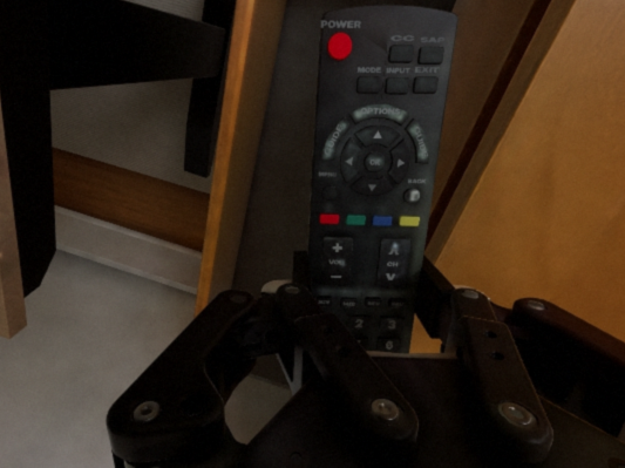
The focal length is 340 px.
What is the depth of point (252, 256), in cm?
76.2
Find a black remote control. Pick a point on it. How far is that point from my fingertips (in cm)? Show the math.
Where the fingertips would meet: at (355, 269), depth: about 16.8 cm
Black remote control: at (391, 54), depth: about 12.1 cm
Ahead = object depth - fingertip depth = 12.1 - 16.8 = -4.7 cm
Right of the fingertips: about 0.3 cm
Down from the fingertips: about -8.0 cm
Distance = sqrt(ahead^2 + right^2 + down^2) = sqrt((-4.7)^2 + 0.3^2 + (-8.0)^2) = 9.3 cm
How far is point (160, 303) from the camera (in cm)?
96.0
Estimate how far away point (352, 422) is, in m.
0.068
